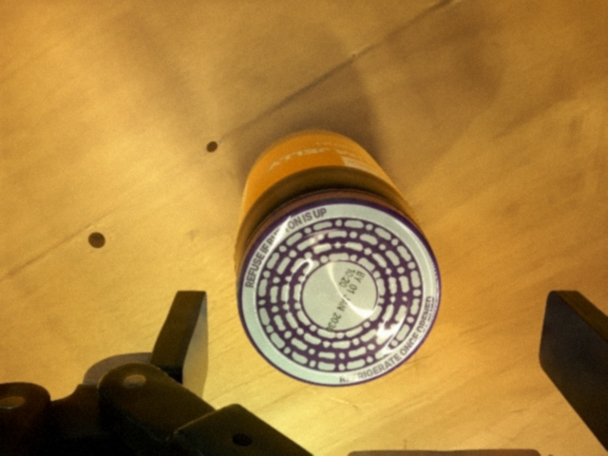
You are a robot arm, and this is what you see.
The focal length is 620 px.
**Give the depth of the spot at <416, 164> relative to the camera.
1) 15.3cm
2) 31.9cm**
2

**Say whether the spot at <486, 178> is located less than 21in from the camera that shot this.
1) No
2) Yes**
2

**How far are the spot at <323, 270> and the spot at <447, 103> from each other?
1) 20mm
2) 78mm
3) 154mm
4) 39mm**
3

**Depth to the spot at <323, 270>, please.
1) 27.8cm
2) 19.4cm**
2

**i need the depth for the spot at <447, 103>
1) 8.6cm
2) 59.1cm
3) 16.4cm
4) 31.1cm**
4

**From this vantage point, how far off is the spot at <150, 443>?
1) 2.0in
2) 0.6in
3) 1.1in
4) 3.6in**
4

